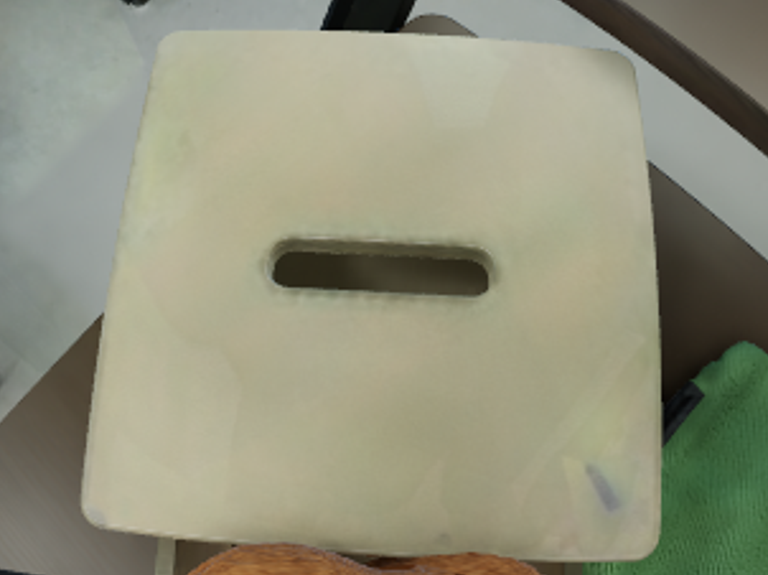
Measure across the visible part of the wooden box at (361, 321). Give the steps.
Physical size ≈ 14.7 cm
Edge pixels: (104, 318), (658, 325)
Size in the image = sqrt((658 - 104)^2 + (325 - 318)^2) = 554 px
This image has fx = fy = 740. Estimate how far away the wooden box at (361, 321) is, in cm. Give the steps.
Distance from the camera = focal length * physical size / size in the image = 740 * 14.7 / 554 = 19.6 cm
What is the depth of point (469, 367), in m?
0.184
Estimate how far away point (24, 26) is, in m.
1.259
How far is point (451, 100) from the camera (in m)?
0.205
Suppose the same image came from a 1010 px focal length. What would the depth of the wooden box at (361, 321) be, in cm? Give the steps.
Distance from the camera = focal length * physical size / size in the image = 1010 * 14.7 / 554 = 26.8 cm
